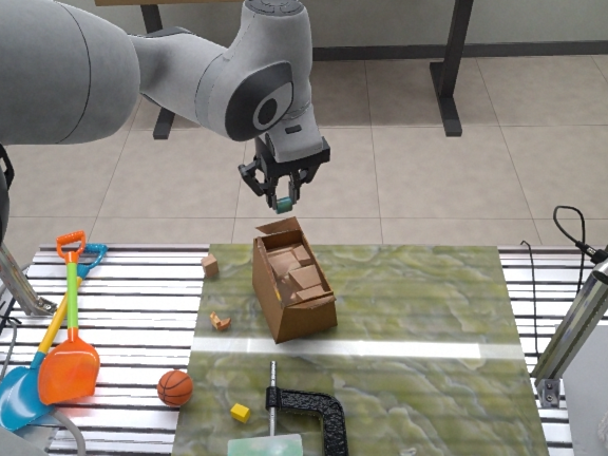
<question>delta depth the point at [430, 158] vs the orange toy shovel at [78, 365]?</question>
<answer>approximately 61.4 inches</answer>
<question>How much distance lies between the cardboard box at [282, 323] and the orange toy shovel at [78, 365], point to point?</question>
<answer>approximately 14.5 inches</answer>
<question>Say how far the small orange toy basketball at [177, 387] is from the point at [474, 192].</question>
<answer>approximately 69.7 inches</answer>
<question>Check: the cardboard box at [282, 323] nearer than 50 inches to camera? (yes/no)</question>
<answer>yes</answer>
<question>Find the distance between the point at [297, 90] and the camera.</question>
<answer>approximately 27.0 inches</answer>
<question>What depth does the camera see the point at [563, 220] at?</question>
<answer>approximately 88.2 inches</answer>
<question>For the point at [474, 192] and the small orange toy basketball at [177, 387], whose distance to the camera is larger?</question>
<answer>the point at [474, 192]</answer>
